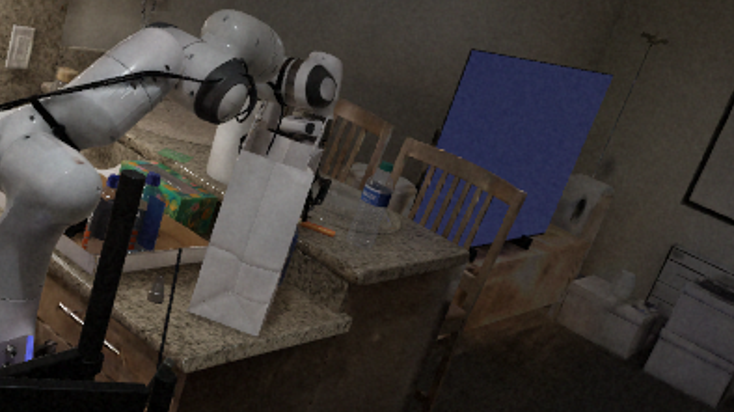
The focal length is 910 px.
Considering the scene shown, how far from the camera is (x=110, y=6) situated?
8.578 feet

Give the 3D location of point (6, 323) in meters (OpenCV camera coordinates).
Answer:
(-0.540, 0.175, 1.324)

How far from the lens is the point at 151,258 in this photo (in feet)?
6.055

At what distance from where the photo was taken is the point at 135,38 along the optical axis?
54.50 inches

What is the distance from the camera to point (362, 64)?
3704 millimetres

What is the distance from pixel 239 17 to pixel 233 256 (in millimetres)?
444

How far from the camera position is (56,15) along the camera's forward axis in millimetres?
2457

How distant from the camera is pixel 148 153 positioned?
227.0 cm

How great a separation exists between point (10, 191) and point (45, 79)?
4.439ft

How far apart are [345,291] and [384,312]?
0.217m

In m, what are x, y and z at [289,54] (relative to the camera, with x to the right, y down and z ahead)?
(-0.284, -0.545, 3.326)

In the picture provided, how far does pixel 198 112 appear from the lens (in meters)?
1.473

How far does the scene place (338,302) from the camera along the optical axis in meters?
1.968
